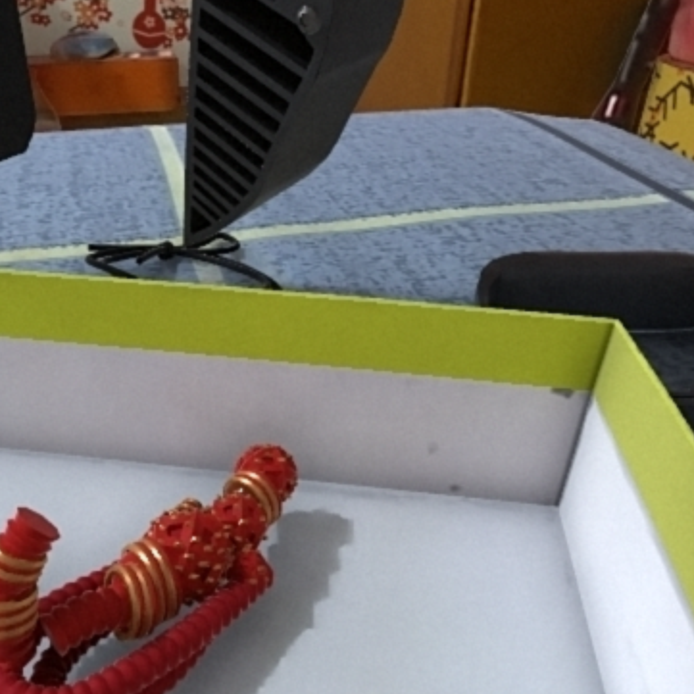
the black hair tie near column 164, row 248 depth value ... 8.1 inches
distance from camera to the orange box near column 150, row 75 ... 57.5 inches
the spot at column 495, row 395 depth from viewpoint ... 4.9 inches
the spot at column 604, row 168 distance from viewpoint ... 11.8 inches
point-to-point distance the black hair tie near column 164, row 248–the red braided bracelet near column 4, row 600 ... 5.4 inches
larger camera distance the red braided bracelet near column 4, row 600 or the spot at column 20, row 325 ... The spot at column 20, row 325
